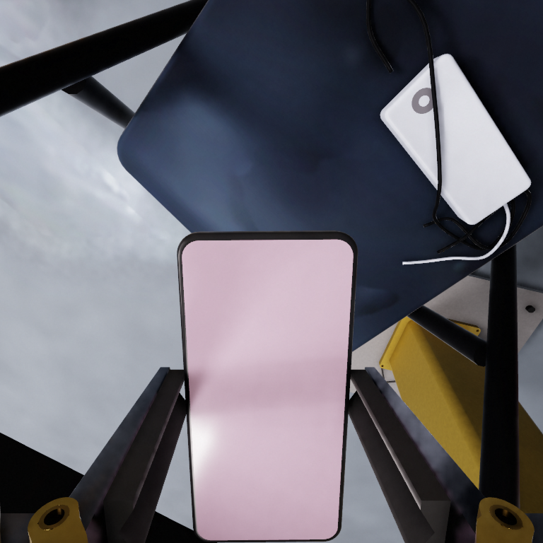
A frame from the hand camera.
The off-center distance of the white power bank at (467, 188) from the gripper centerline is 20.2 cm to the right.
As shown by the wrist cam, the gripper reaches the white power bank at (467, 188) in aim by moving up.
Ignoring sideways offset, the white power bank at (467, 188) is ahead of the fingertips along the approach axis by 18.5 cm.
